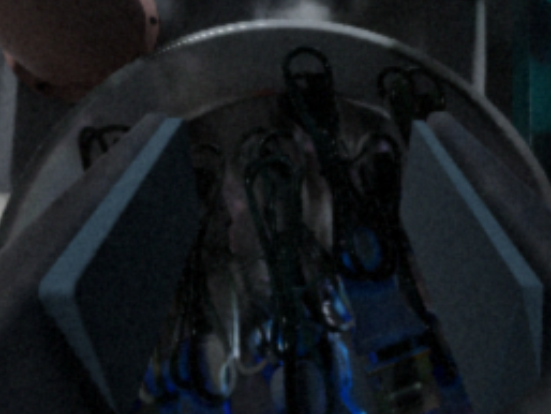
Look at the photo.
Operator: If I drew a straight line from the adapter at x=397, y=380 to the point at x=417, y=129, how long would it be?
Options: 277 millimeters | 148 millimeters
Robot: 148 millimeters
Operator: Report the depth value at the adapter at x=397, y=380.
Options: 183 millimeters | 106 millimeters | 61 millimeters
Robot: 183 millimeters
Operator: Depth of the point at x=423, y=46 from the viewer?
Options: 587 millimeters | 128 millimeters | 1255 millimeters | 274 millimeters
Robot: 587 millimeters
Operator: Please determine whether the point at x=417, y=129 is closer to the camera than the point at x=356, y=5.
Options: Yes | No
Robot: Yes
